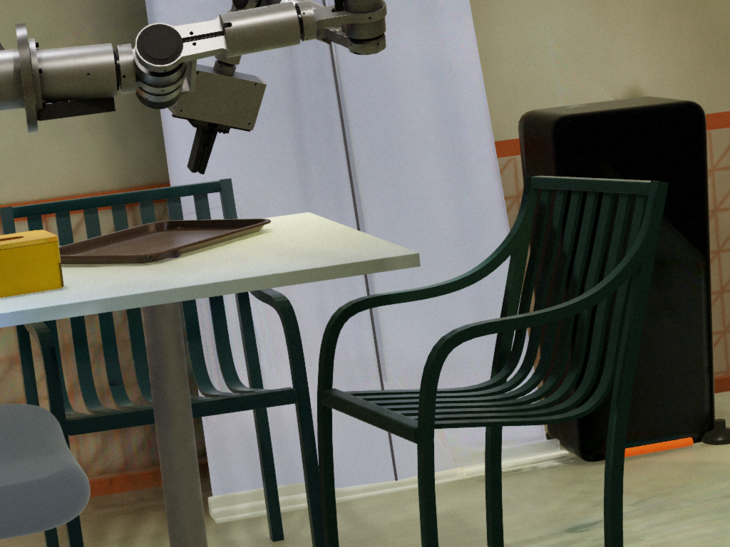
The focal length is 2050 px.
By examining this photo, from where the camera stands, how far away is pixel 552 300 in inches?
159.27

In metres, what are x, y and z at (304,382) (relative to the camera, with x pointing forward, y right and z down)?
(4.080, -0.121, 0.218)

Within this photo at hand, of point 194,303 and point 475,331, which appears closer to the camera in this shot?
point 475,331

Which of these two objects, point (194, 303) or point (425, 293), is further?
point (194, 303)

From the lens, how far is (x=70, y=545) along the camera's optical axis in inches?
156.57

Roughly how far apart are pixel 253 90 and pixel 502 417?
0.823m

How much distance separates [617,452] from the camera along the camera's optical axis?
376.2 cm

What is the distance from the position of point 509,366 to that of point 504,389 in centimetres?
9.4

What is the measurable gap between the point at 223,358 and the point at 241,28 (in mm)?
1502

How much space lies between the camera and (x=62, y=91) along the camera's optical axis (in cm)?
307.7

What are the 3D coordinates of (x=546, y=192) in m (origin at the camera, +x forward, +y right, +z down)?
(4.147, 0.368, -0.164)

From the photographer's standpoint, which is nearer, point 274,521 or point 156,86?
point 156,86

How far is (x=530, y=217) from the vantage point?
4.195 metres

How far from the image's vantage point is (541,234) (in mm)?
4140

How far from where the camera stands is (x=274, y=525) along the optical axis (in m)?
4.476

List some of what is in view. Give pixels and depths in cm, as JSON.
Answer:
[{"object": "green chair", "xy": [388, 411], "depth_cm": 377.4}, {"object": "brown tray", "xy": [167, 236], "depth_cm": 407.3}, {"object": "yellow tissue box", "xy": [45, 273], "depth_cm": 352.3}]

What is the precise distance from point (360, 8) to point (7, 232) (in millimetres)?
1516

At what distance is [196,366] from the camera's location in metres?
4.440
